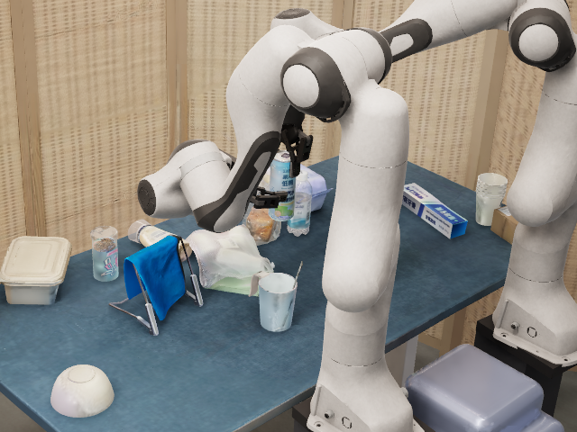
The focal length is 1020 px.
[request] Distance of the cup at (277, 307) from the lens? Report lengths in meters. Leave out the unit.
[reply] 2.10
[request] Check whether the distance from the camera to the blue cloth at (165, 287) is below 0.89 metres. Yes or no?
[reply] no
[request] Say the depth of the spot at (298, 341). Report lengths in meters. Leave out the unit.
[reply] 2.11
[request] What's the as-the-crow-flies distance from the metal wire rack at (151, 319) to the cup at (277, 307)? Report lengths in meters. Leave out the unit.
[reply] 0.26
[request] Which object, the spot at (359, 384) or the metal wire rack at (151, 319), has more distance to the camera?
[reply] metal wire rack at (151, 319)
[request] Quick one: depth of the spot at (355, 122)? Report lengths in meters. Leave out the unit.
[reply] 1.58
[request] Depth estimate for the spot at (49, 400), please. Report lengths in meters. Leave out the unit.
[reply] 1.90
